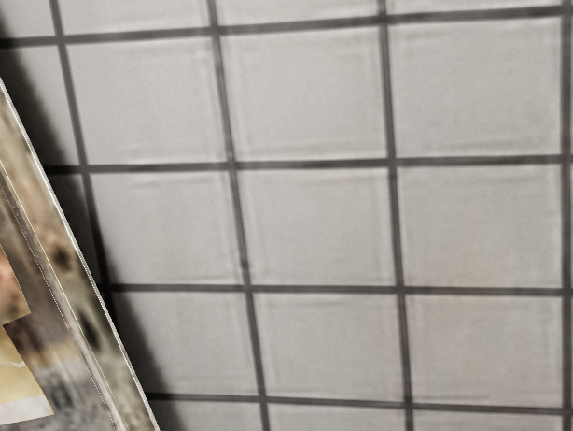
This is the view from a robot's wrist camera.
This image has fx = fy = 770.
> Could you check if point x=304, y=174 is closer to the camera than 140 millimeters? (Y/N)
N
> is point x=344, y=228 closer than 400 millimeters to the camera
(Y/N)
Y
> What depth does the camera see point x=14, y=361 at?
249 millimeters
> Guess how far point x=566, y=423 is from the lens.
218 millimeters
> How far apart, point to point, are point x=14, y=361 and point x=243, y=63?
116 millimeters
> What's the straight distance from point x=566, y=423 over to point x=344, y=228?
87 millimeters
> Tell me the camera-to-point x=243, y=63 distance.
216 millimeters
